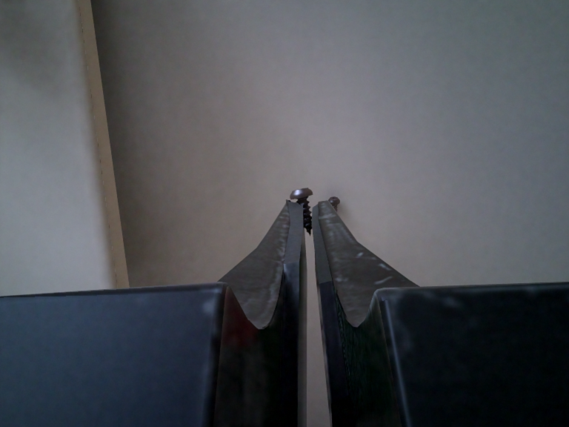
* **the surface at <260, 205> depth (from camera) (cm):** 28.6
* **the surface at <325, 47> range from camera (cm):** 26.0
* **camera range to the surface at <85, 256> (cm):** 21.8
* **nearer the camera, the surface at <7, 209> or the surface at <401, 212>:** surface at <7, 209>
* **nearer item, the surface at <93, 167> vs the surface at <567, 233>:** surface at <93, 167>
